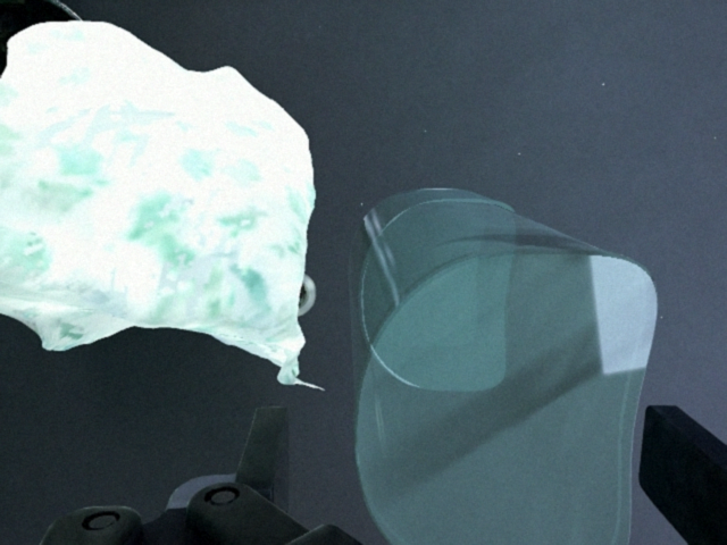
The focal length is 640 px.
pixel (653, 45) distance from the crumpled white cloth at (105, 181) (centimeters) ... 31.0
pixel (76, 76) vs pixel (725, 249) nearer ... pixel (76, 76)
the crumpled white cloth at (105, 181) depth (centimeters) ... 17.9
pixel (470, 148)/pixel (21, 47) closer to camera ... pixel (21, 47)
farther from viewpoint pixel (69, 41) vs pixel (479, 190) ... pixel (479, 190)
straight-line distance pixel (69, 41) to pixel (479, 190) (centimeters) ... 23.1
